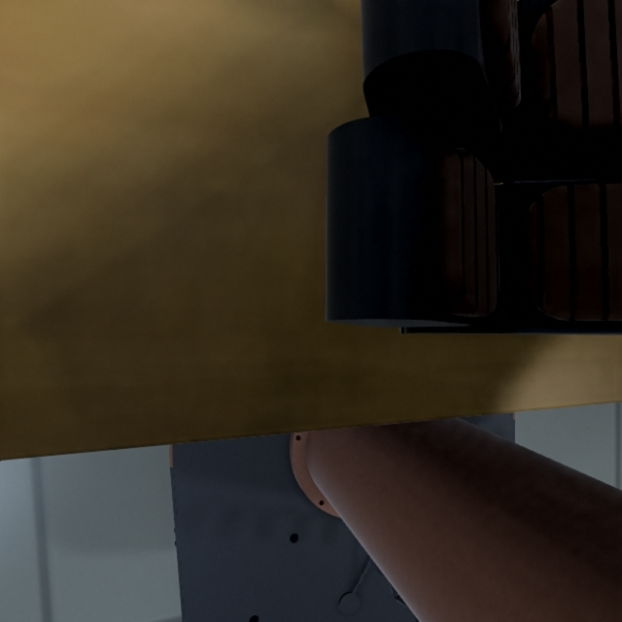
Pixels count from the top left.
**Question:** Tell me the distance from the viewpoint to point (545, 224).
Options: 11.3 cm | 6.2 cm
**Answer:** 6.2 cm

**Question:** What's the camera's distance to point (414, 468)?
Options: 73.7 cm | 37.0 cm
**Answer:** 37.0 cm

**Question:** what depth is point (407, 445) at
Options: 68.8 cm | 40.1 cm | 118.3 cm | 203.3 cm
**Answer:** 40.1 cm

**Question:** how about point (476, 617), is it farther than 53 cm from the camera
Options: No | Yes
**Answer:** No

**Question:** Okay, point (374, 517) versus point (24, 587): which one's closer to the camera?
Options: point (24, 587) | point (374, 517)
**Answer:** point (374, 517)

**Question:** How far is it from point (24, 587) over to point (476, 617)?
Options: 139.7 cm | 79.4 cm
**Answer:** 79.4 cm

